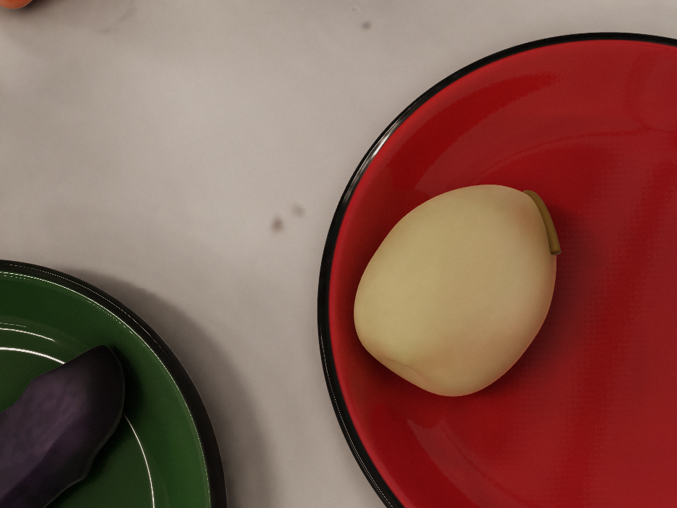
Q1. In three-dimensional space, how far apart are the surface at (388, 64) and the purple eggplant at (6, 456) in millimetres? Answer in JSON.
A1. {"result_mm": 247}

Q2. Range to the surface at (575, 355) in millimetres? Answer in JSON.
A2. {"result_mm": 320}

Q3. When you look at this photo, can you tell me which of the two, the surface at (388, 64) or the yellow pear at (459, 340), is positioned farther away from the camera that took it? Answer in JSON.
A3. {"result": "surface at (388, 64)"}

Q4. How far off is the purple eggplant at (6, 456) from whoever took this picture in millimetres? Answer in JSON.
A4. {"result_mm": 291}

Q5. the depth at the surface at (385, 224) in millimetres? Answer in JSON.
A5. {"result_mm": 328}

Q6. Depth-wise, which is further back, the surface at (84, 464) or the surface at (329, 203)? Answer in JSON.
A6. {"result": "surface at (329, 203)"}

Q7. What's the length of the vector from the surface at (385, 224) to the yellow pear at (459, 340) in millimetres? Answer in JSON.
A7. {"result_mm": 80}

